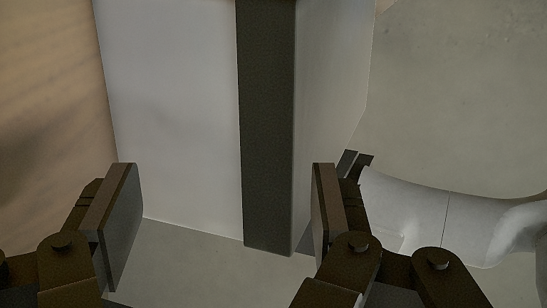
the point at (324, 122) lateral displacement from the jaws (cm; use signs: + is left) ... -4
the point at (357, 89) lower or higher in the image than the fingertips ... higher
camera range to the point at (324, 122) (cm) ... 25
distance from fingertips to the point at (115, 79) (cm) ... 8
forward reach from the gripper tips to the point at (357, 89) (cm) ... 15
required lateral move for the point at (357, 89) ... right
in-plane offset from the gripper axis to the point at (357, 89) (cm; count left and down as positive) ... -7, 3
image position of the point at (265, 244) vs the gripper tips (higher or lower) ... lower
